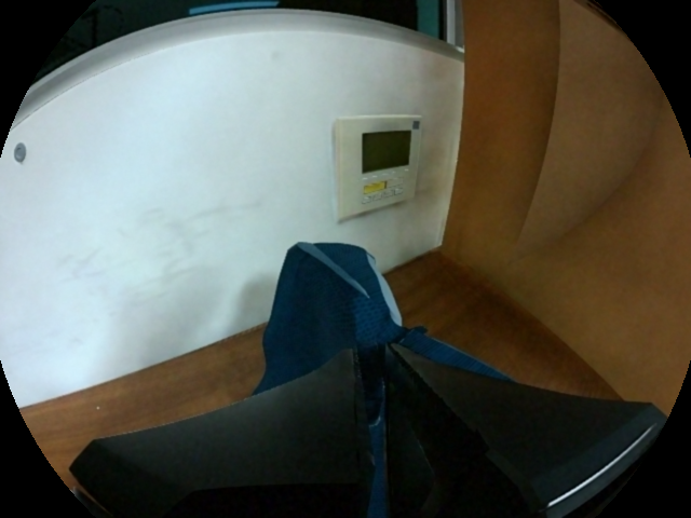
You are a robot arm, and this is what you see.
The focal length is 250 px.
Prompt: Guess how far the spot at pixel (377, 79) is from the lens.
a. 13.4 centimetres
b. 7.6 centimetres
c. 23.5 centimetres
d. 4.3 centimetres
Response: c. 23.5 centimetres

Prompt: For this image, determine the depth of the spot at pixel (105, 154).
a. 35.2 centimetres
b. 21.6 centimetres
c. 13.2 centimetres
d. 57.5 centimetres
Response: c. 13.2 centimetres

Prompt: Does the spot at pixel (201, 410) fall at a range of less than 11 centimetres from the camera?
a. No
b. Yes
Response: a. No

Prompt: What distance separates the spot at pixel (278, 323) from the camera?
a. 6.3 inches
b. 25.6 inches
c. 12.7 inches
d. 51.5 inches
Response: a. 6.3 inches

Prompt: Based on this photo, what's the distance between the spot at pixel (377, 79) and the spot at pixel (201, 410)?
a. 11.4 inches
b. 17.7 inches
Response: b. 17.7 inches

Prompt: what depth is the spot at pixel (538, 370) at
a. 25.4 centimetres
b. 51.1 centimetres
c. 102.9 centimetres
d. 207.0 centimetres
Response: a. 25.4 centimetres

